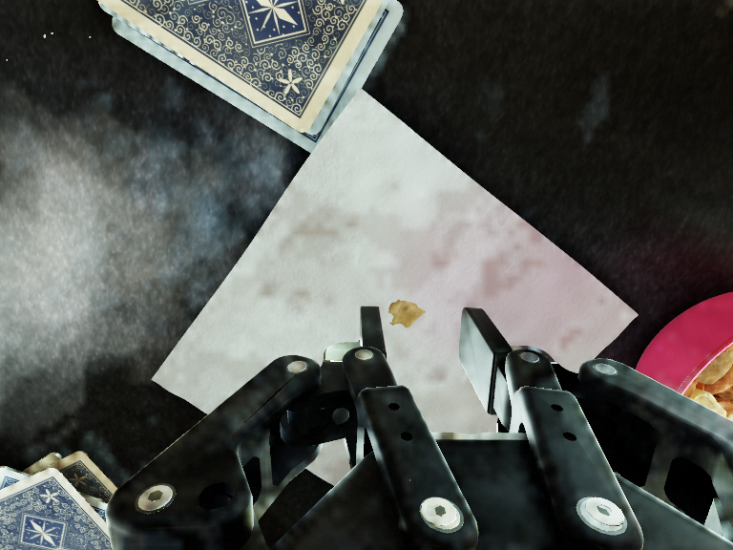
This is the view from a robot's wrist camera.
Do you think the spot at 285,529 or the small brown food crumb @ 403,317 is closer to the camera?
small brown food crumb @ 403,317
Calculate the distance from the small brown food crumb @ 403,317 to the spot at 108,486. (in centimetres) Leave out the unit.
17.8
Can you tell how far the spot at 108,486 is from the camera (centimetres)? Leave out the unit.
23.1
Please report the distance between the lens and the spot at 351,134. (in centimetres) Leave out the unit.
16.8
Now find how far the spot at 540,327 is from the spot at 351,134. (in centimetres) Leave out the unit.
12.4
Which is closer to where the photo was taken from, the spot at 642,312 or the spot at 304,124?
spot at 304,124
